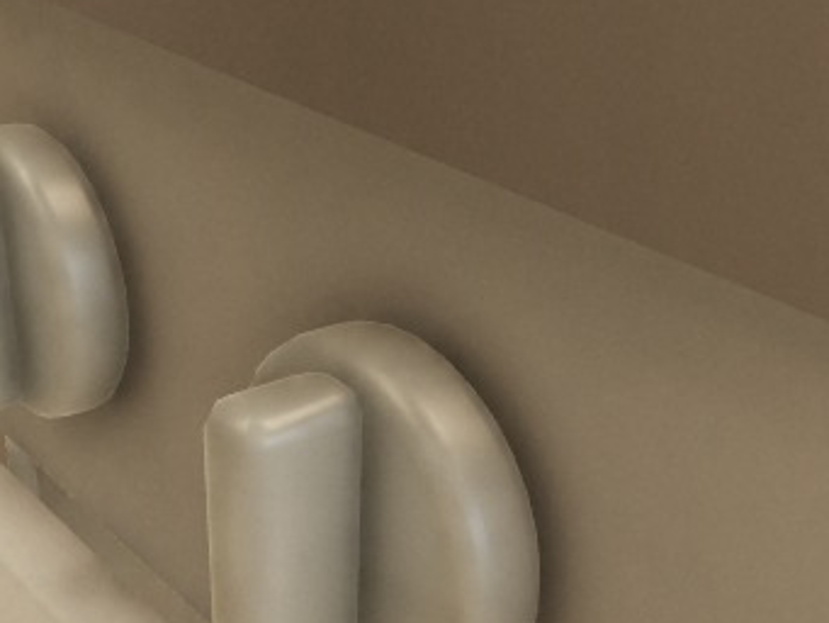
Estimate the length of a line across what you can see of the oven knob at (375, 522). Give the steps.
Physical span ≈ 2.7 cm
Edge pixels: (209, 531), (532, 515)
Span in pixels = √((532 − 209)² + (531 − 515)²) = 323 px
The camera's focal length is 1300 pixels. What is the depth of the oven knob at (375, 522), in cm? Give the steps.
Depth = focal length × physical span / span in pixels = 1300 × 2.7 / 323 = 10.9 cm
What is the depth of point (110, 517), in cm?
18.3
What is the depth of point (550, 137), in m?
0.088
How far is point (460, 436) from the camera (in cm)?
10.4
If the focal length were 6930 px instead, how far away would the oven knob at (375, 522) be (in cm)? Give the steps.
Depth = focal length × physical span / span in pixels = 6930 × 2.7 / 323 = 57.9 cm
